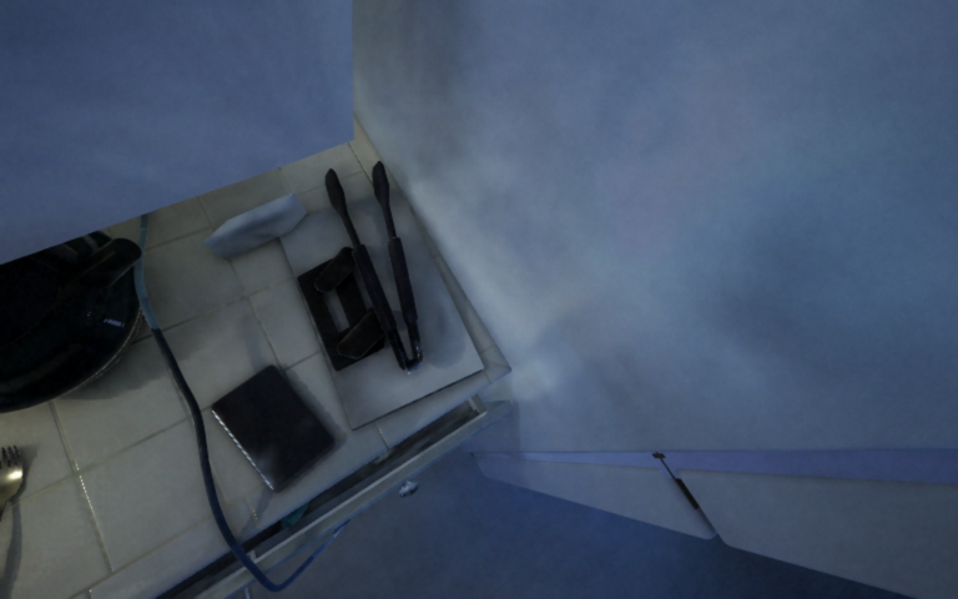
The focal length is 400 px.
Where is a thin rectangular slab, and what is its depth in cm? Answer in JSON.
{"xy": [247, 411], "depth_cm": 46.5}
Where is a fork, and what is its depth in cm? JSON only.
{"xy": [14, 482], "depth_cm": 40.9}
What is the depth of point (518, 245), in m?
0.378
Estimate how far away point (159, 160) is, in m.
0.316
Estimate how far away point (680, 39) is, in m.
0.174
